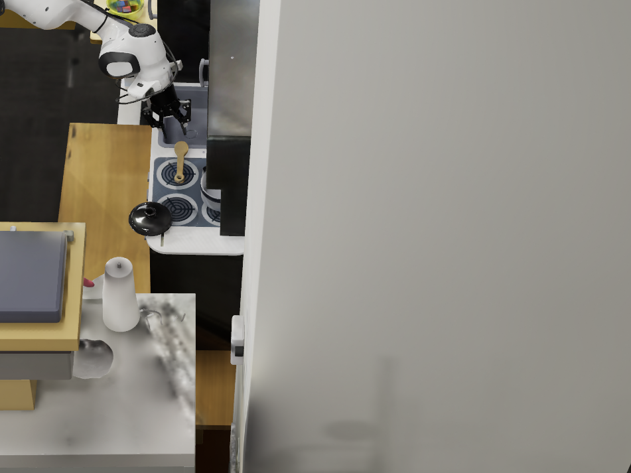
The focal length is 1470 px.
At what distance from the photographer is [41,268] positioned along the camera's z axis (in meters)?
3.20

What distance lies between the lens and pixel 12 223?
3.34 m

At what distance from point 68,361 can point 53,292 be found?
0.16m

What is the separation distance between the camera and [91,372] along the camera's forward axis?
3.37 m

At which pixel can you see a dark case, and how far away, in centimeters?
[12, 270], 319.0 centimeters

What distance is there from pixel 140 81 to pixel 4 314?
3.369 feet

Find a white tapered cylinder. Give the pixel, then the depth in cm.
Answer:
(120, 315), 345.7 cm

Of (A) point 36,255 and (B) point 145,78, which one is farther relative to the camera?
(B) point 145,78

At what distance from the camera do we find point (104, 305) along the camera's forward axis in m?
3.46

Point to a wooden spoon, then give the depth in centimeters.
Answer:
(180,154), 416.5 centimeters

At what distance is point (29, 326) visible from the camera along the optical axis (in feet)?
10.35

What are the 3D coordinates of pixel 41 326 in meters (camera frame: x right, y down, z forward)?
(-0.587, 0.193, 3.156)

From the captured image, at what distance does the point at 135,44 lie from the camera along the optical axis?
3.87 meters

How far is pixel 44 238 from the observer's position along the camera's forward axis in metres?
3.25

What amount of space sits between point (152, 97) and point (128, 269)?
0.75 meters

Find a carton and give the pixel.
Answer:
[0, 395]

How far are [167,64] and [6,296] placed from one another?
3.369 feet

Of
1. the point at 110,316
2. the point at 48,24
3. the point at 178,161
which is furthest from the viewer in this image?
the point at 178,161

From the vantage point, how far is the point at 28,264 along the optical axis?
3205 mm

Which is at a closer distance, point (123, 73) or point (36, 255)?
point (36, 255)

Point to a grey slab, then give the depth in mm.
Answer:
(44, 362), 3200 mm

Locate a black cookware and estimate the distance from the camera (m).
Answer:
(145, 223), 3.973 m

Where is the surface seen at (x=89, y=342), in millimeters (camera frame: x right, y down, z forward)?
(-519, 244, 3381)
